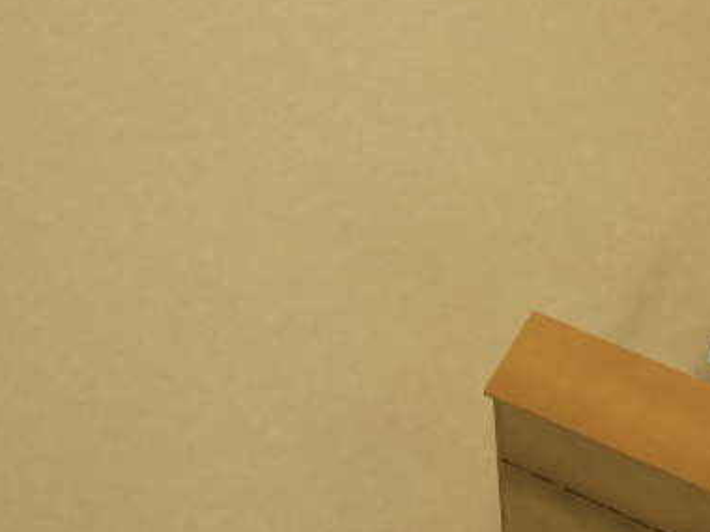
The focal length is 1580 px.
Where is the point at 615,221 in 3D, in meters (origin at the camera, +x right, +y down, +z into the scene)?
(0.481, -0.083, 2.928)

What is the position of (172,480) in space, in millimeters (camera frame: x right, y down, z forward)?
(-314, 370, 2710)

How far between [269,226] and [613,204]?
0.646m

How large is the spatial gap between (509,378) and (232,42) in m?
1.799

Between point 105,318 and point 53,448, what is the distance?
0.281 meters

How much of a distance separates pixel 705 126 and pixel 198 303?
1021mm

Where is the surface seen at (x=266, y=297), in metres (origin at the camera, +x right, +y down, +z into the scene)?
(-0.164, 0.059, 2.911)

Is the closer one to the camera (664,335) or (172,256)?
(664,335)

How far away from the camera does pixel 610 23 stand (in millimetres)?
3212

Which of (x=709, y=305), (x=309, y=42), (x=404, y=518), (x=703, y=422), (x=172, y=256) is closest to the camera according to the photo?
(x=703, y=422)

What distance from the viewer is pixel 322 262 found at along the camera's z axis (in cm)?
294.4

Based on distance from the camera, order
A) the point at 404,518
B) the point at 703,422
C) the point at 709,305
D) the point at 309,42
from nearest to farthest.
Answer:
1. the point at 703,422
2. the point at 404,518
3. the point at 709,305
4. the point at 309,42

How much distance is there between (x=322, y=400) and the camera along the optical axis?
2.772 m

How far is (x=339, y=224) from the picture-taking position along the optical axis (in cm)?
299.0

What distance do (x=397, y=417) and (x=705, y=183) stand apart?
0.745 metres

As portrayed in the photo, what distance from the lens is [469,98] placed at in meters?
3.137

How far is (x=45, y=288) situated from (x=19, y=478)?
404 mm

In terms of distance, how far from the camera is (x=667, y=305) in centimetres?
281.1

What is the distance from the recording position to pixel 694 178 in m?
2.966

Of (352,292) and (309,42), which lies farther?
(309,42)

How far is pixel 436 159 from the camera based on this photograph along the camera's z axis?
3.057 meters

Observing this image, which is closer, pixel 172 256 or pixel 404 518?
pixel 404 518

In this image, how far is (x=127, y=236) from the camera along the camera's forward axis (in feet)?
9.936
